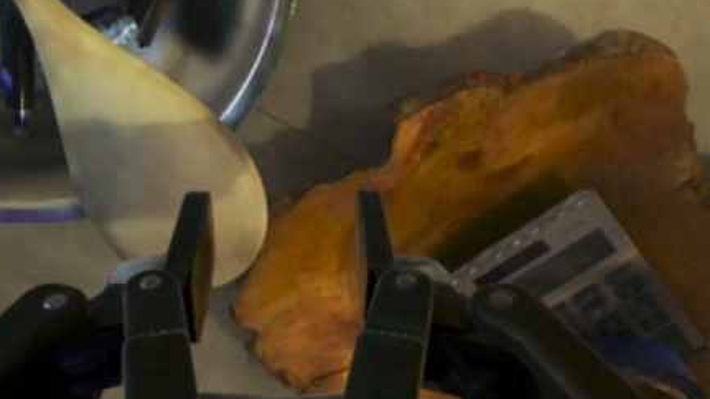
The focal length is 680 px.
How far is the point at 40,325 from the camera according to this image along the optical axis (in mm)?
126

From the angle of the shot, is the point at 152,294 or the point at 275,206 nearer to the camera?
the point at 152,294

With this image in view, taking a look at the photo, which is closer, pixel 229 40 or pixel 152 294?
pixel 152 294

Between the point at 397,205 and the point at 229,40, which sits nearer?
the point at 229,40

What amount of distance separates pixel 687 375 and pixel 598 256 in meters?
0.079

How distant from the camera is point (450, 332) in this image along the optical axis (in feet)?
0.457

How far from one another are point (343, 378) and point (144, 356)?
0.759ft

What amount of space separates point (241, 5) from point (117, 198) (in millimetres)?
86

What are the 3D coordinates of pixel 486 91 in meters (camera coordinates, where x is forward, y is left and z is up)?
(0.266, -0.050, 0.041)

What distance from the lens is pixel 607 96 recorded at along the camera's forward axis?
0.290m

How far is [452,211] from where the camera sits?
1.072ft

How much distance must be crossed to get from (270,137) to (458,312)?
0.196 meters

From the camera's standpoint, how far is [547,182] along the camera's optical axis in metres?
0.325

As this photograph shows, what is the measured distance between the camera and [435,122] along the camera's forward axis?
0.897ft

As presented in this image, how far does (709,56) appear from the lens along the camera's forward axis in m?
0.333

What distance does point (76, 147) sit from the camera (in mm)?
228

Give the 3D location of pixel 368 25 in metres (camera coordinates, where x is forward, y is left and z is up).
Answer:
(0.305, -0.006, 0.078)
